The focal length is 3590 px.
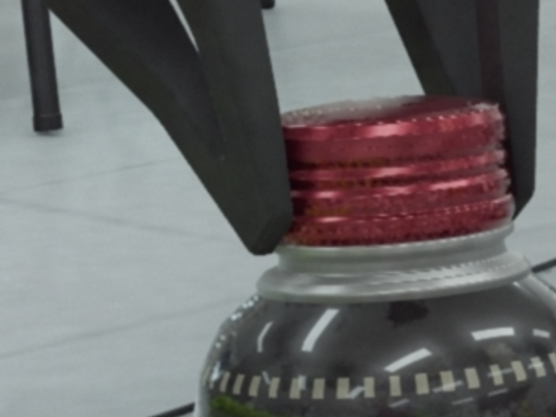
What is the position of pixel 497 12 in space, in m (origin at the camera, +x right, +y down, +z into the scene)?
(0.034, -0.030, 0.560)

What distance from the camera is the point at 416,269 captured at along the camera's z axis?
0.542m

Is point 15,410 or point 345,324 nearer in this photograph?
point 345,324

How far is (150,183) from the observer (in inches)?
98.60

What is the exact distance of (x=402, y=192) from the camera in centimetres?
54.0

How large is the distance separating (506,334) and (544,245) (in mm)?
1699

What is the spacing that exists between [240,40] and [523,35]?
48 millimetres

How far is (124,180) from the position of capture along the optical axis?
8.269 ft

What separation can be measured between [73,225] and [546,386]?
6.033 ft

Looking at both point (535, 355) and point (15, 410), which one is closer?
point (535, 355)

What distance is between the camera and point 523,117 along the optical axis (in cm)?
56.0

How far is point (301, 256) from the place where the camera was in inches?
21.52

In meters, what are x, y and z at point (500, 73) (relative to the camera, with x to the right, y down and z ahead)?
(0.035, -0.021, 0.560)

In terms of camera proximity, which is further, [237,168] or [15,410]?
[15,410]

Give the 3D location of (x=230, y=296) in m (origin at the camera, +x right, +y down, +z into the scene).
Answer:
(-0.028, 0.052, 2.130)

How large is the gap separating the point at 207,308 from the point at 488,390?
1.571 metres

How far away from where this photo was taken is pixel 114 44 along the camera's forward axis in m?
0.574

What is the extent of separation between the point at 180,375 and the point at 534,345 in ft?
4.618

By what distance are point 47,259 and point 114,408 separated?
0.400 metres

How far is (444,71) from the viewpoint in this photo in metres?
0.583

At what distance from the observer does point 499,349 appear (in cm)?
53.5
